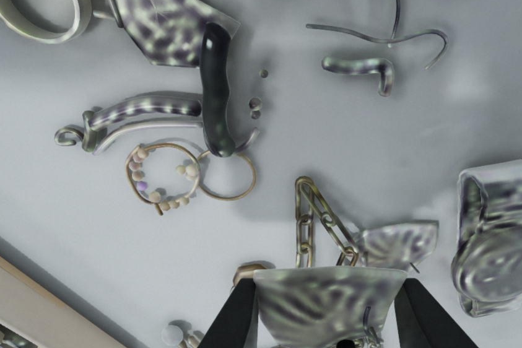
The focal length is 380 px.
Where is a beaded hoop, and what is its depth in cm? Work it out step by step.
Pixel: (195, 169)
Edges: (132, 150), (189, 195)
Size in pixels = √((189 - 132)² + (195 - 150)²) = 73 px
True size ≈ 2.4 cm
Depth = focal length · true size / size in pixels = 380 · 2.4 / 73 = 12.5 cm
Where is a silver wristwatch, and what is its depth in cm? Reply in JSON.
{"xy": [506, 239], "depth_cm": 13.2}
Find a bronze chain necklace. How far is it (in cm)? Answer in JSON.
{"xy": [336, 221], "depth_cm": 14.0}
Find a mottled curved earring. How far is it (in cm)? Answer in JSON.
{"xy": [93, 126], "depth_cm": 11.7}
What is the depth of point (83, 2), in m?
0.096
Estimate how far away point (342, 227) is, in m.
0.141
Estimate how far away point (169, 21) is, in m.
0.099
